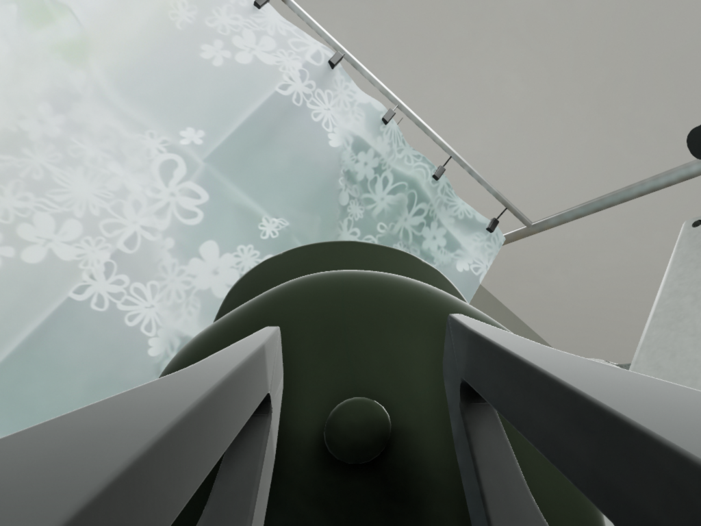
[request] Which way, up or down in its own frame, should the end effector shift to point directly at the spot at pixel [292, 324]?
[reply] down
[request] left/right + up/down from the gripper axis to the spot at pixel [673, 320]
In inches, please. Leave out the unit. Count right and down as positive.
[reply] [8.6, 4.2]
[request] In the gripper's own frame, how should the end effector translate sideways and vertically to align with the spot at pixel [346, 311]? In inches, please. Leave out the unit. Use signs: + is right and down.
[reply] [-0.2, 0.4]
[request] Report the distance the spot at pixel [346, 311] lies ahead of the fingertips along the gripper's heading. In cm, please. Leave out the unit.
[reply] 3.4
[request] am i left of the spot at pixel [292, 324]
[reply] no
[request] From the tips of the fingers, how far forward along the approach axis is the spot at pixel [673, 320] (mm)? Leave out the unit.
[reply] 190
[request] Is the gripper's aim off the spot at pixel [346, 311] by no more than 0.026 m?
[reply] yes
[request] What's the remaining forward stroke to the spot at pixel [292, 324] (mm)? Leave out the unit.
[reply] 31
